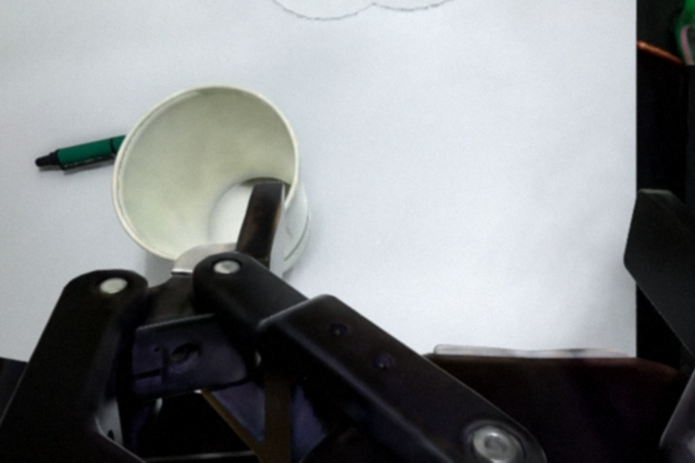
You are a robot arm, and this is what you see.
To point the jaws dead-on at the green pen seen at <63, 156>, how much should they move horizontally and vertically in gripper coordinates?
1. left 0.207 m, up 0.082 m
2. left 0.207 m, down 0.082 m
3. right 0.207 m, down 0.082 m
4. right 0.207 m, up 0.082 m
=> 2.
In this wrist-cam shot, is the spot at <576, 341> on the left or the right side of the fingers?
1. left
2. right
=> 2.
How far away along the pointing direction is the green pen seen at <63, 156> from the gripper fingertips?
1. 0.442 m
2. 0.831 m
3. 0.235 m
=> 3.
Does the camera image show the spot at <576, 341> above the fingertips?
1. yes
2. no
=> 2.
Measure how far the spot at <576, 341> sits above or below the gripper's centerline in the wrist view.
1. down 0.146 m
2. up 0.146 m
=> 1.
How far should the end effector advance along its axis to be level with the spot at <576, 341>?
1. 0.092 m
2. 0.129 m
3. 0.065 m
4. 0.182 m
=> 2.
